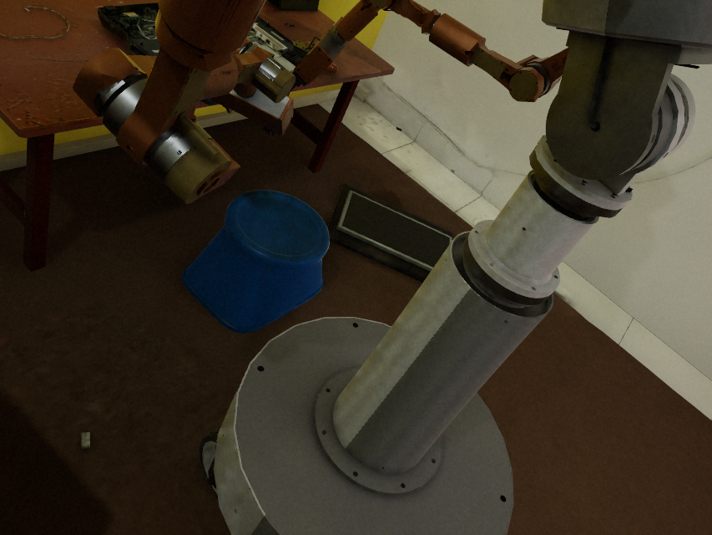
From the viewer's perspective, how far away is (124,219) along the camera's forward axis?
1647 millimetres

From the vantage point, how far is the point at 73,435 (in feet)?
3.873

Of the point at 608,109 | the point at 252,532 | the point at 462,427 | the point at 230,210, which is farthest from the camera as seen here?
the point at 230,210

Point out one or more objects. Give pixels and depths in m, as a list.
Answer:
- black screen panel (365, 233): 1.994 m

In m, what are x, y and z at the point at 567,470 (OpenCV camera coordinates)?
(0.605, 0.579, 1.636)

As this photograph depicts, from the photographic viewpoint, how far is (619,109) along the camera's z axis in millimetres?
559

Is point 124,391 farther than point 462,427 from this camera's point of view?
Yes

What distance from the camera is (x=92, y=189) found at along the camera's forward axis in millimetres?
1679

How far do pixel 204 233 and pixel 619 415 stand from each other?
4.806ft

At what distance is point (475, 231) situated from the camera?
76.7 cm

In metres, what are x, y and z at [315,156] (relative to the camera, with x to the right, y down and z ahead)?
(-0.152, -0.412, 2.150)

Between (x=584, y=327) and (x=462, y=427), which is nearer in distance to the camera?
(x=462, y=427)

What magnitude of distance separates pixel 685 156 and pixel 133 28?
1858 millimetres

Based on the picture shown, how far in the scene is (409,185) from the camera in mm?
2405

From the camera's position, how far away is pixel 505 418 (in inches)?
66.29

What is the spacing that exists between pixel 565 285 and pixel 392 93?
117.3cm

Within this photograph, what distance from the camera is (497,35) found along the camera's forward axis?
2312 mm

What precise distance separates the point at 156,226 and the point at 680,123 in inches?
55.83
